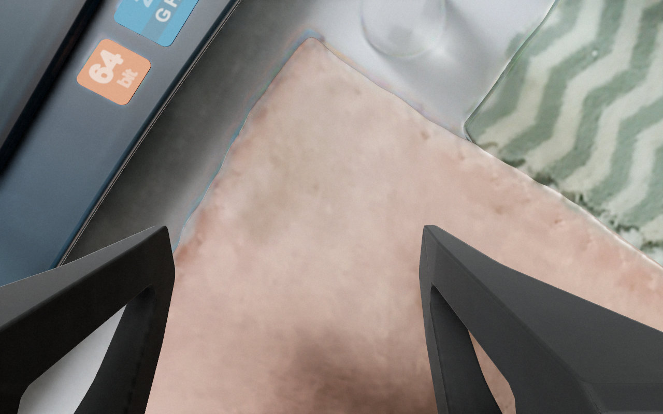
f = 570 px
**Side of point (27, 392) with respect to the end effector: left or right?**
left

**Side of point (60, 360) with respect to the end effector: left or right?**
left

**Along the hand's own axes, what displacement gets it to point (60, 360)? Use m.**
0.09 meters left, then 0.07 meters down, then 0.03 meters forward

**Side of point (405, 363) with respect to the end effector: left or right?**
right

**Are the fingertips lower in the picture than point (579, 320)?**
no

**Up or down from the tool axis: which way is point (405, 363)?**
down

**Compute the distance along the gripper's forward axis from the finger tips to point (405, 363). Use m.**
0.04 meters

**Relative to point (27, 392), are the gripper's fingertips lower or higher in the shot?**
higher

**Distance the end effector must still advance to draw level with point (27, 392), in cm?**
3 centimeters

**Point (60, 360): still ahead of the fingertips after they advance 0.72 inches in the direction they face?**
yes

